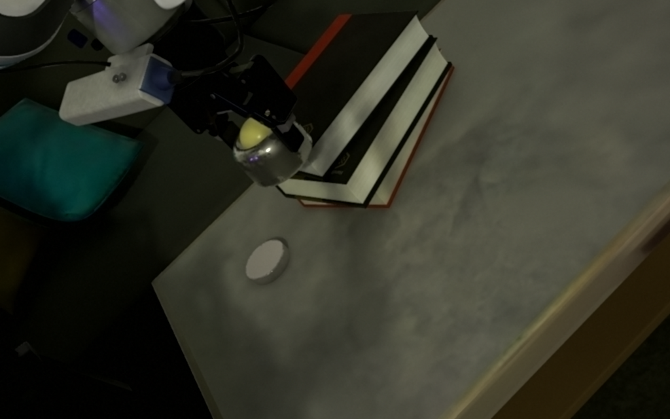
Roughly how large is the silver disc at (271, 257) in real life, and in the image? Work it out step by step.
Physical size ≈ 6.2 cm
Opposite edges: (250, 279), (284, 245)
Apparent size = √((284 - 250)² + (279 - 245)²) = 48 px
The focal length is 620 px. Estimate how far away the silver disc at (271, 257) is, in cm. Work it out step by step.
Distance = focal length · physical size / apparent size = 620 · 6.2 / 48 = 80.1 cm
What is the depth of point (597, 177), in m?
0.62
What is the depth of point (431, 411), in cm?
56.6
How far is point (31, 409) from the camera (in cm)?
102.7
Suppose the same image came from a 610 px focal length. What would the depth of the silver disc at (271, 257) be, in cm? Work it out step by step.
Distance = focal length · physical size / apparent size = 610 · 6.2 / 48 = 78.8 cm
